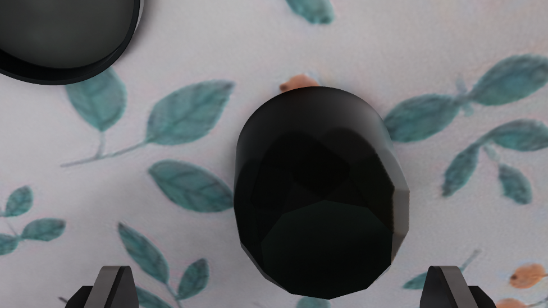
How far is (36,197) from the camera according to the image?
0.234 m

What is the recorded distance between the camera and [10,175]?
227 mm

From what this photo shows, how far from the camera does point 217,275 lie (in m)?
0.264

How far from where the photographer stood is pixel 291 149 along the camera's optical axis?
16.6 cm

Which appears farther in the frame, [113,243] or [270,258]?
[113,243]

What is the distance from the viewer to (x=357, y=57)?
0.641 feet

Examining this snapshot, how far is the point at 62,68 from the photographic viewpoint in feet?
0.638

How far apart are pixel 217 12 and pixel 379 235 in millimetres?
110

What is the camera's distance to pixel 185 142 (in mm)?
217

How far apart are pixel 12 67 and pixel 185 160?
0.084m

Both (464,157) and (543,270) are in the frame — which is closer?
(464,157)

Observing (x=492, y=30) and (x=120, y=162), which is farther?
(x=120, y=162)

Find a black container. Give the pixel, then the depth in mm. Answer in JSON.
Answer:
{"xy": [338, 198], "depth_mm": 153}

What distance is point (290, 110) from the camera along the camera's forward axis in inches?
7.38

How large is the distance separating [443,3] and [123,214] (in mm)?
186

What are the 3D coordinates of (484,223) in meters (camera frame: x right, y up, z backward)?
(0.114, -0.038, -0.244)

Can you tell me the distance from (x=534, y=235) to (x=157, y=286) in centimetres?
21.8

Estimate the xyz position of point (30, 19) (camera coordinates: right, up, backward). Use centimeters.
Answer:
(-10.0, 5.5, -18.4)
